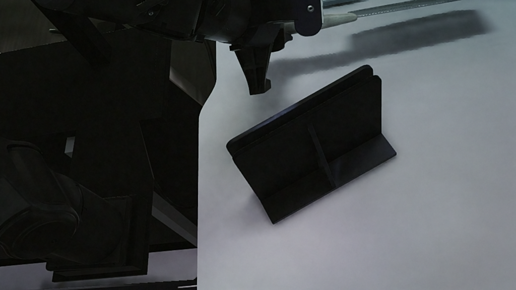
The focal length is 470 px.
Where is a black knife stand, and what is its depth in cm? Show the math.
Location: (329, 152)
Opposite edges: (248, 183), (381, 108)
Size in the image = √((381 - 248)² + (183 - 108)²) = 153 px
True size ≈ 15.8 cm
Depth = focal length × true size / size in the image = 470 × 15.8 / 153 = 48.5 cm
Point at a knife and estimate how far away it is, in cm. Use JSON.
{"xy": [348, 16], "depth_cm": 54.1}
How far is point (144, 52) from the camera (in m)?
0.68
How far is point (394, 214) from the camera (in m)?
0.50
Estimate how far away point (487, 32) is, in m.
0.57
